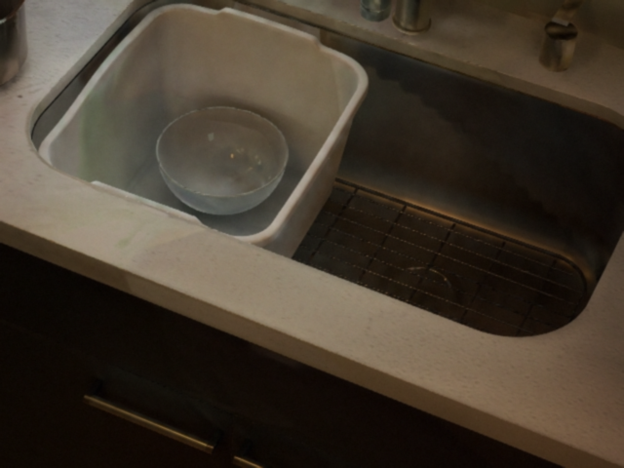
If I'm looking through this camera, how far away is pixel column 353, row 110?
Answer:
The estimated depth of pixel column 353, row 110 from the camera is 2.08 m.
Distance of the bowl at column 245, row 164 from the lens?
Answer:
The bowl at column 245, row 164 has a depth from the camera of 2.25 m.
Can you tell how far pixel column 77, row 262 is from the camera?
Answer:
The distance from the camera to pixel column 77, row 262 is 1.86 m.
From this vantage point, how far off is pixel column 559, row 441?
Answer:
From where the picture was taken, pixel column 559, row 441 is about 1.70 m away.
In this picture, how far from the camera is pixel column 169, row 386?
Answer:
Pixel column 169, row 386 has a depth from the camera of 1.96 m.
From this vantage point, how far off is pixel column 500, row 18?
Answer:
Pixel column 500, row 18 appears at a camera distance of 2.17 m.
